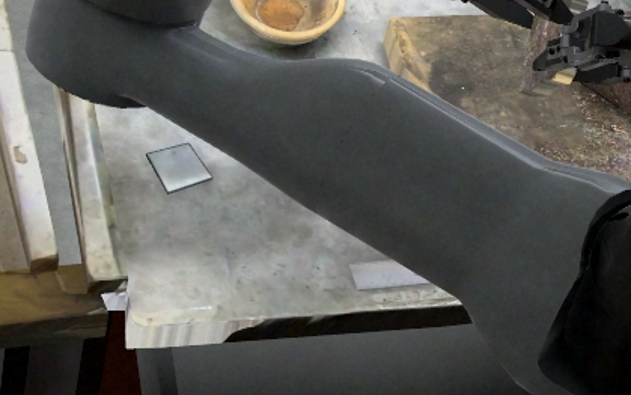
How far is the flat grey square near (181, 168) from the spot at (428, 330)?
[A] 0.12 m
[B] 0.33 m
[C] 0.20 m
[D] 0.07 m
[B]

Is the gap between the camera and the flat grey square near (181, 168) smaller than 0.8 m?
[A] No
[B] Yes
[A]

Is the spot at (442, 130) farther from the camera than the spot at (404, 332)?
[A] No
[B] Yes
[A]

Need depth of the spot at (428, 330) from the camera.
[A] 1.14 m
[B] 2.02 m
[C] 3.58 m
[B]

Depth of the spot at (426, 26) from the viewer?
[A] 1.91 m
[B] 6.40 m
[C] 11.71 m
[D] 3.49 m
[A]

